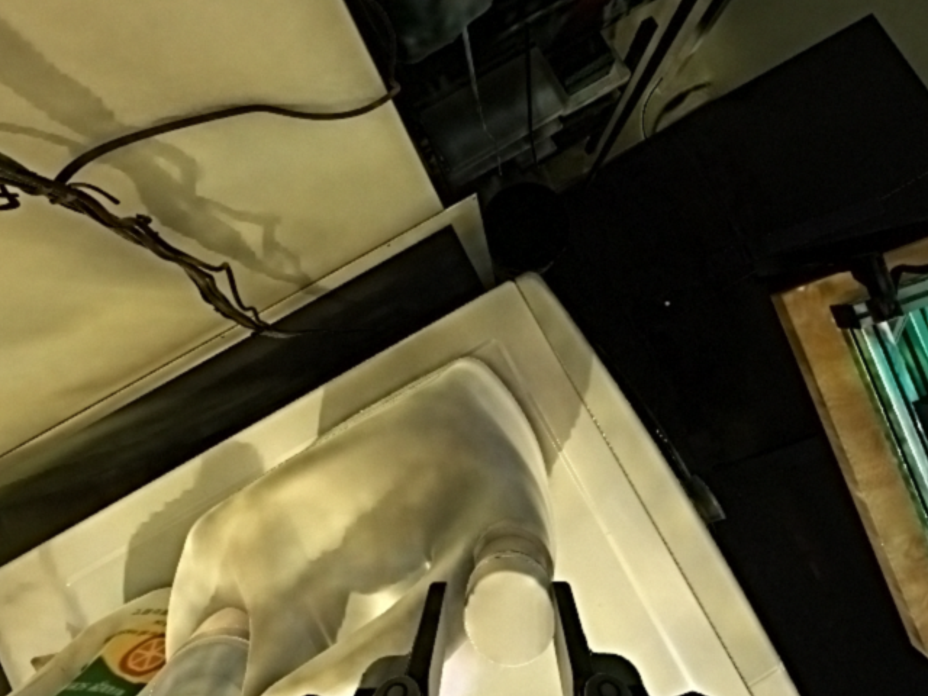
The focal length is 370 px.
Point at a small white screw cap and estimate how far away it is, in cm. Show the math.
Pixel: (512, 605)
Edge pixels: (464, 609), (553, 609)
Span in pixels = 553 - 464 = 89 px
Physical span ≈ 3.2 cm
Distance = focal length × physical span / span in pixels = 370 × 3.2 / 89 = 13.3 cm
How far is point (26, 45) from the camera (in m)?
0.12
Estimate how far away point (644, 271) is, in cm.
141.2
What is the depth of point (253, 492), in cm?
20.6
